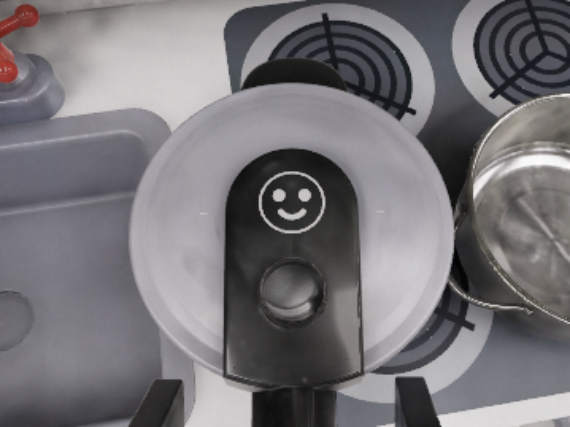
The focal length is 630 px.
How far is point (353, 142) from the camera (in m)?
0.262
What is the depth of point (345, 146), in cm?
26.0
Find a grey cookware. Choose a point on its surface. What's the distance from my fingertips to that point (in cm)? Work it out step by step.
Where the fingertips would meet: pixel (289, 410), depth ≈ 16.2 cm
Grey cookware: pixel (318, 196), depth ≈ 23.8 cm
Ahead = object depth - fingertip depth = 23.8 - 16.2 = 7.6 cm
Right of the fingertips ≈ 0.9 cm
Down from the fingertips ≈ -5.3 cm
Distance = sqrt(ahead^2 + right^2 + down^2) = sqrt(7.6^2 + 0.9^2 + (-5.3)^2) = 9.3 cm
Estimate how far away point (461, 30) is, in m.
0.400
